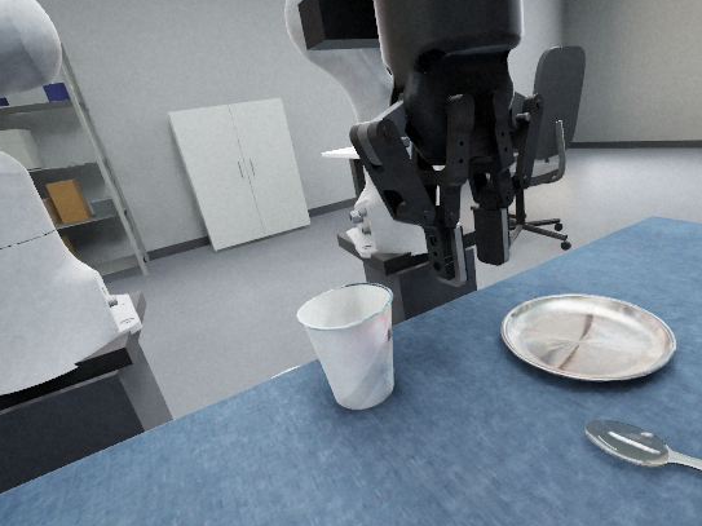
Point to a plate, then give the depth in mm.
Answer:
(587, 328), 350 mm

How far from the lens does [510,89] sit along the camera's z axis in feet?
0.717

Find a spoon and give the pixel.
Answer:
(625,438)

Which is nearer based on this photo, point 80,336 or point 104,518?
point 104,518

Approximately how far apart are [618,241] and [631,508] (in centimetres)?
42.9

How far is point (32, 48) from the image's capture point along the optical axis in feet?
1.313

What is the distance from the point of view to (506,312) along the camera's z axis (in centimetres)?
41.0

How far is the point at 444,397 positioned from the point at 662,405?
6.11 inches

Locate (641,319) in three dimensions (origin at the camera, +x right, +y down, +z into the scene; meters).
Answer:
(0.271, 0.052, 0.333)

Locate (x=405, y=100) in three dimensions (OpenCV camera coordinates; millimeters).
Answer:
(28, -80, 189)

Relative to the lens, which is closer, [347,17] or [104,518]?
[347,17]

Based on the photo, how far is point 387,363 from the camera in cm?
31.7

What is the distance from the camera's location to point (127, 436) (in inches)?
19.35

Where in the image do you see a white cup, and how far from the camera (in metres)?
(335, 335), 0.288 metres

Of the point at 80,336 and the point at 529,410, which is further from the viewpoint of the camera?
the point at 80,336

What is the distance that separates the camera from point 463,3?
6.54 inches

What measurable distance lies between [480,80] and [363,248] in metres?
0.436

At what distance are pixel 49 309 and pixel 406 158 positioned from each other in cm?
44.1

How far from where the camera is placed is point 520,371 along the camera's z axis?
0.319 m

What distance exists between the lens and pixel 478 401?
0.980ft
